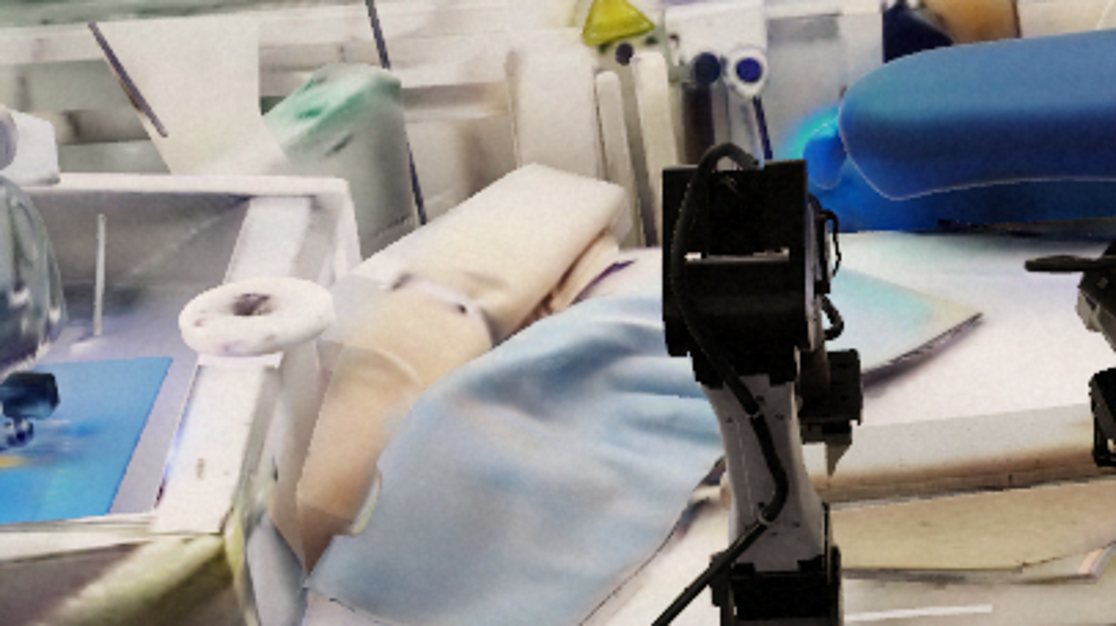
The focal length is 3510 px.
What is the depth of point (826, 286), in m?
2.461
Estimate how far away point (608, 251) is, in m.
3.213
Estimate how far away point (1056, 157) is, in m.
3.124
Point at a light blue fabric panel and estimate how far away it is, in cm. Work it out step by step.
Pixel: (600, 476)
Edges: (423, 390), (659, 549)
Size in pixels = √((659 - 423)² + (549 - 390)²) = 285 px
True size ≈ 23.6 cm
Distance = focal length · true size / size in pixels = 3510 · 23.6 / 285 = 290.7 cm
